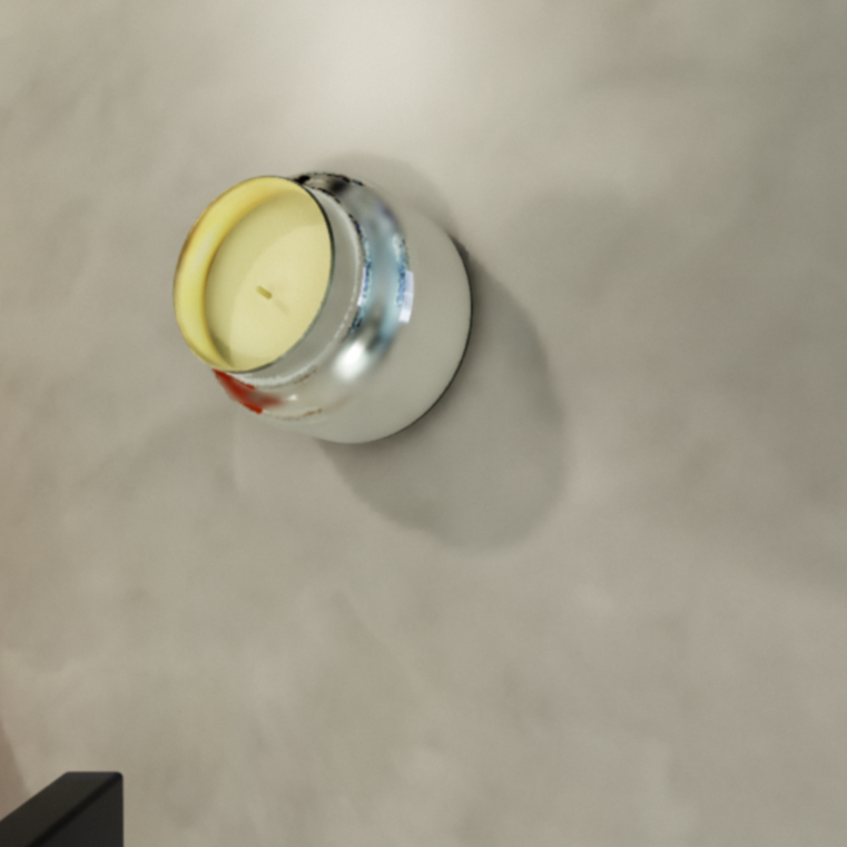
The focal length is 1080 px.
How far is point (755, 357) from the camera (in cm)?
30.3
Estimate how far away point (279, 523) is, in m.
0.37
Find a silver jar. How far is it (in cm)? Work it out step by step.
Location: (302, 351)
Edge pixels: (193, 222), (448, 387)
Size in pixels = sqrt((448 - 193)^2 + (387 - 222)^2) = 304 px
Real size ≈ 9.0 cm
Distance = focal length * real size / size in pixels = 1080 * 9.0 / 304 = 32.0 cm
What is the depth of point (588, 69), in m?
0.34
